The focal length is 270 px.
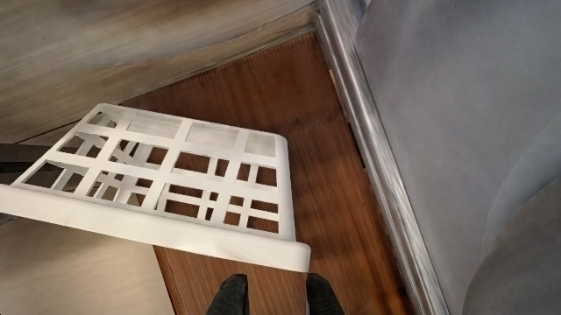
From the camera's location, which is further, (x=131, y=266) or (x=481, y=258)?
(x=131, y=266)

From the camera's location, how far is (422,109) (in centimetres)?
11.1

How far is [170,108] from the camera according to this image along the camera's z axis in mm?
209

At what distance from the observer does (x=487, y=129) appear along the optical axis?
7.8 cm

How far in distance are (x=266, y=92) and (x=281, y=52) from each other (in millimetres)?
32

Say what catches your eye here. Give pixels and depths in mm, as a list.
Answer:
- white plastic basket (239,143): 140 mm

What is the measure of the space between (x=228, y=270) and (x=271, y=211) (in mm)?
56

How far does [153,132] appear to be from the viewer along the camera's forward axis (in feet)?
0.583

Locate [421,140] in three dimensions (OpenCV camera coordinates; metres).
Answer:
(0.062, -0.008, 0.121)

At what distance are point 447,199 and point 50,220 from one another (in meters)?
0.164

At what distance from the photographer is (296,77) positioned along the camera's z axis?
0.668ft

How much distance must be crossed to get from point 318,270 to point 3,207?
0.588 ft

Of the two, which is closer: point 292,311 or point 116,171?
point 116,171

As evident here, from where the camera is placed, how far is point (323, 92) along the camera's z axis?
0.202m

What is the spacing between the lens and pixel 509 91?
6.7 centimetres

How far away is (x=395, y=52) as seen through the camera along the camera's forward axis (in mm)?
116

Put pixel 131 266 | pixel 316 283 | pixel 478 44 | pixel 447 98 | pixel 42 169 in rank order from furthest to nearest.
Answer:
pixel 131 266 → pixel 42 169 → pixel 316 283 → pixel 447 98 → pixel 478 44

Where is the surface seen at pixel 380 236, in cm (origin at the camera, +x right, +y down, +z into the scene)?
(7.3, 5.8, 19.9)
